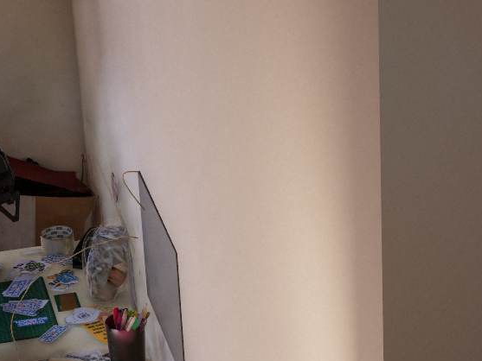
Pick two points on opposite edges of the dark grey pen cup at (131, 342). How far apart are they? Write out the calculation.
Actual size ≈ 8.2 cm
Opposite edges: (107, 343), (145, 342)
Apparent size = √((145 - 107)² + (343 - 342)²) = 38 px
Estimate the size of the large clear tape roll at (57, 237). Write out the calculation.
Actual size ≈ 8.1 cm
Opposite edges: (40, 240), (74, 240)
Apparent size = 74 - 40 = 34 px
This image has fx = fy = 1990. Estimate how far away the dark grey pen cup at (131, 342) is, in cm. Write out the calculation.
Depth = focal length × actual size / apparent size = 1990 × 8.2 / 38 = 429.4 cm
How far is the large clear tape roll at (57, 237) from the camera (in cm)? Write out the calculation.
Depth = focal length × actual size / apparent size = 1990 × 8.1 / 34 = 474.1 cm
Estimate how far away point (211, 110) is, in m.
3.25
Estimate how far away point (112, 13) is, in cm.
427.2
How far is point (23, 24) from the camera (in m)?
5.03
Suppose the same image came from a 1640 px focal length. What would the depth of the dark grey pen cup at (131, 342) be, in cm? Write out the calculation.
Depth = focal length × actual size / apparent size = 1640 × 8.2 / 38 = 353.9 cm
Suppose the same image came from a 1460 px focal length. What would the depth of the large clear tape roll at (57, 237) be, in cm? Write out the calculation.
Depth = focal length × actual size / apparent size = 1460 × 8.1 / 34 = 347.8 cm
